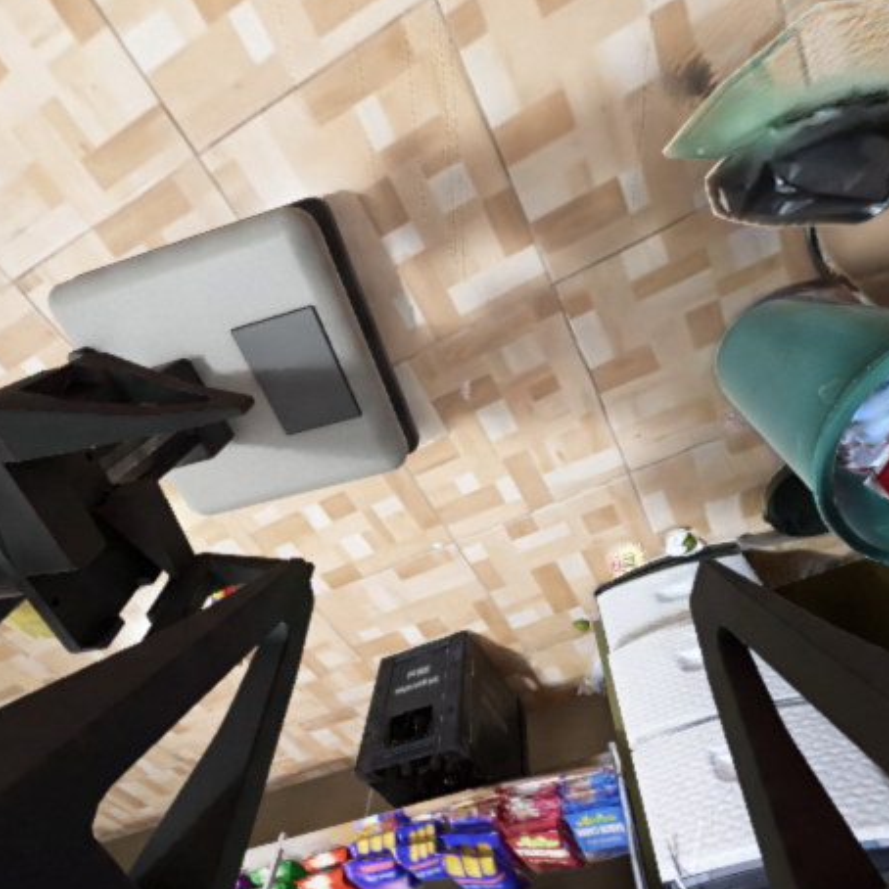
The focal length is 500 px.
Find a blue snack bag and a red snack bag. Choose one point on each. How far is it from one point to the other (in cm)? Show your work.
Blue snack bag: pixel (582, 799), depth ≈ 105.2 cm
Red snack bag: pixel (531, 844), depth ≈ 103.6 cm
Gap in the image plane ≈ 13.8 cm
Depth gap = 105.2 − 103.6 = 1.6 cm
Total distance = √(gap in the image plane² + depth gap²) = √(13.8² + 1.6²) = 13.9 cm
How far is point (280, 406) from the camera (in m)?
0.871
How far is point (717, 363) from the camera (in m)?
1.011
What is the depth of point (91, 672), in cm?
6.6
